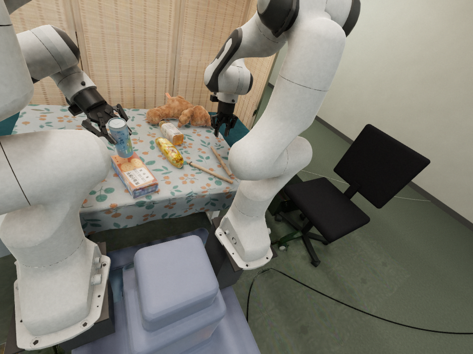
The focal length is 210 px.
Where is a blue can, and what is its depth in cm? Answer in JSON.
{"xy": [125, 145], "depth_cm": 71.8}
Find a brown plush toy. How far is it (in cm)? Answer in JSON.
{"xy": [200, 115], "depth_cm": 119.4}
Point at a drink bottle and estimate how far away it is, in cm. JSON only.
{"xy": [166, 127], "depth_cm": 104.2}
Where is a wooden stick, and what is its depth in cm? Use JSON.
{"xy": [189, 162], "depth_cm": 95.6}
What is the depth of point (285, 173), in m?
0.55
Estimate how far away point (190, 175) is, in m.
0.91
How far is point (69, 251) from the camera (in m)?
0.42
